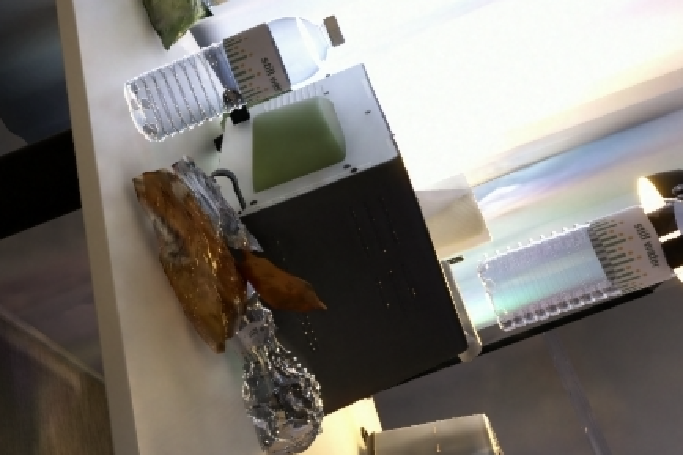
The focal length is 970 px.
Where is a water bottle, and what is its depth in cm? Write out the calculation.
Position in the image: (570, 257)
Edges: (588, 222), (611, 295)
Span in pixels = √((611 − 588)² + (295 − 222)²) = 77 px
True span ≈ 6.0 cm
Depth = focal length × true span ÷ span in pixels = 970 × 6.0 ÷ 77 = 75.6 cm
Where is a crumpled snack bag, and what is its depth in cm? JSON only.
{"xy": [177, 197], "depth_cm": 75.8}
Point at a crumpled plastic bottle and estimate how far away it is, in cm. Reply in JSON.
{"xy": [296, 403], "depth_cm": 83.1}
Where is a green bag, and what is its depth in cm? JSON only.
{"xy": [166, 5], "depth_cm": 108.2}
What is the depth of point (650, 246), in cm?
75.3
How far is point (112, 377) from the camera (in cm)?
59.8
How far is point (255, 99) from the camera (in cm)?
84.4
